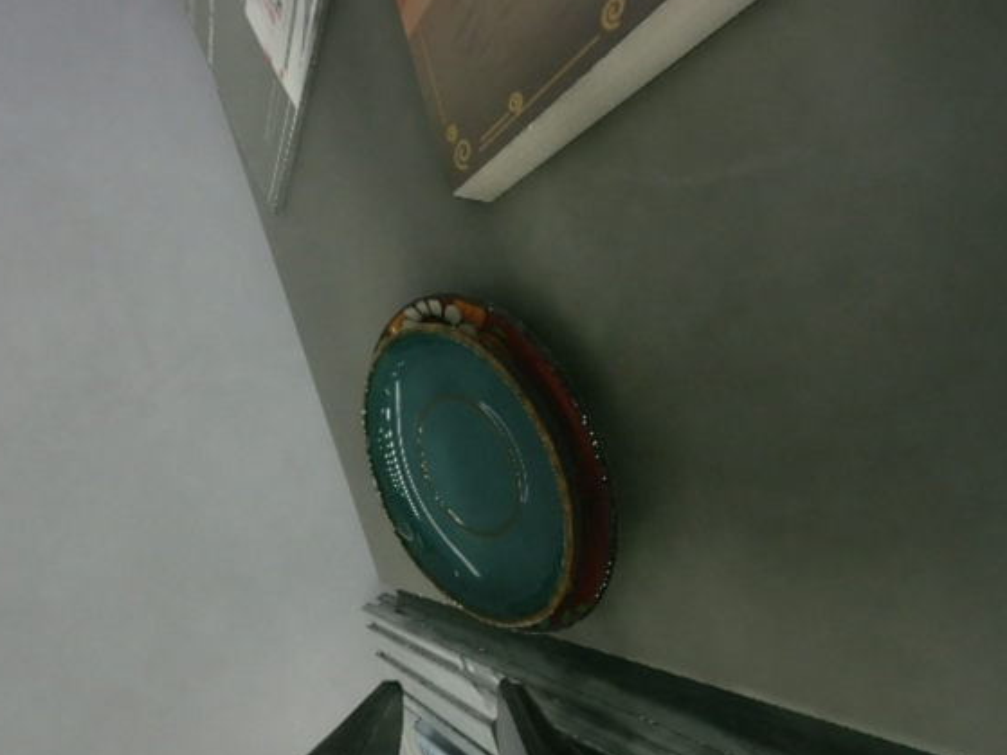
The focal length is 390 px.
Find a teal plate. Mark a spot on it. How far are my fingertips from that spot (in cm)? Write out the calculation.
Where the fingertips would meet: pixel (450, 667), depth ≈ 9.2 cm
Teal plate: pixel (427, 408), depth ≈ 19.9 cm
Ahead = object depth − fingertip depth = 19.9 − 9.2 = 10.7 cm
Right of the fingertips ≈ -1.6 cm
Down from the fingertips ≈ -5.7 cm
Distance = √(ahead² + right² + down²) = √(10.7² + (-1.6)² + (-5.7)²) = 12.2 cm
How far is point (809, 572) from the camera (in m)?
0.108
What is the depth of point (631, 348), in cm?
13.0
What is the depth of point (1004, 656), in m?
0.085
